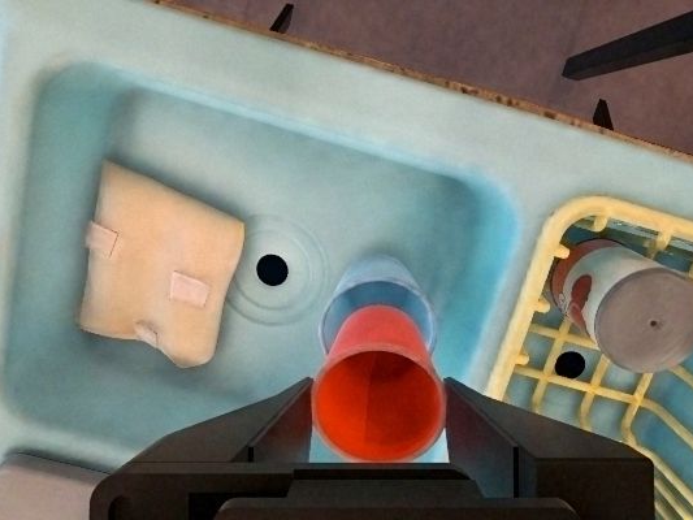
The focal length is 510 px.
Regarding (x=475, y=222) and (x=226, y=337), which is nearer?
(x=475, y=222)

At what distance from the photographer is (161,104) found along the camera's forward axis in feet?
0.860

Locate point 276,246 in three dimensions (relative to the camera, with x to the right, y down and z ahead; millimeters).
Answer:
(-38, -7, 281)

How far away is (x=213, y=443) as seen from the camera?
0.315 feet

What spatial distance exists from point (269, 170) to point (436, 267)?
102mm

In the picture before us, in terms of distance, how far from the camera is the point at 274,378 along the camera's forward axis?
296mm

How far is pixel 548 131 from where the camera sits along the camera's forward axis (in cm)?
20.0

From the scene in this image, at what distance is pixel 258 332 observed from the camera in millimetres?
290

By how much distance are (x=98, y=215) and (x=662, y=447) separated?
325 mm

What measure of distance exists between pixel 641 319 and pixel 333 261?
15.0cm

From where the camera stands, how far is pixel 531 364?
0.926ft

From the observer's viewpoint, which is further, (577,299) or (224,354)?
(224,354)

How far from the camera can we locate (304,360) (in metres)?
0.293

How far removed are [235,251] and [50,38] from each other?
0.386 ft

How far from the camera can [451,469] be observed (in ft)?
0.266

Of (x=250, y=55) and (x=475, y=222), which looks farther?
(x=475, y=222)

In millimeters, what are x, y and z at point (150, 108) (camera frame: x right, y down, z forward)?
(-99, -76, 263)

